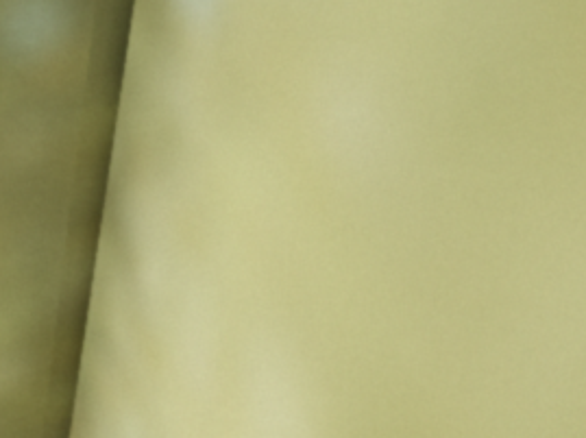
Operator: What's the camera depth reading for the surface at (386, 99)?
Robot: approx. 1.24 m
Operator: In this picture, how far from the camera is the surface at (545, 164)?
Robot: approx. 1.07 m
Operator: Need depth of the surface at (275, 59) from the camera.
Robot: approx. 1.40 m
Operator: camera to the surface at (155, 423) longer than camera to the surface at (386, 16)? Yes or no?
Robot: yes
